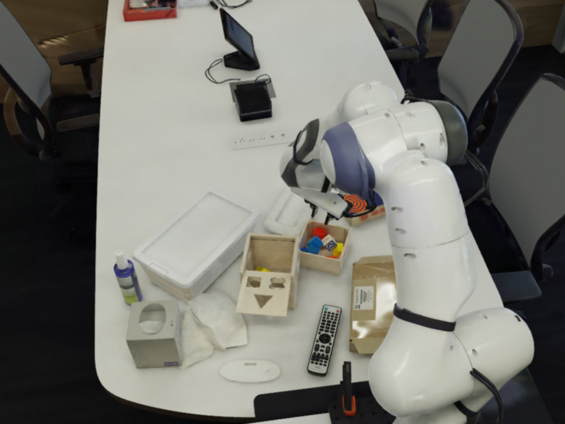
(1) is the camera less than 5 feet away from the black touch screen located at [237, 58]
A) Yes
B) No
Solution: B) No
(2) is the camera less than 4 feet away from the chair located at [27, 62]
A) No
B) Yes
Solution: A) No
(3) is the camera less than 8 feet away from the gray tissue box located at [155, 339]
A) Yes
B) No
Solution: A) Yes
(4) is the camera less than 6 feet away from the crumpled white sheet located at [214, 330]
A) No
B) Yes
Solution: B) Yes
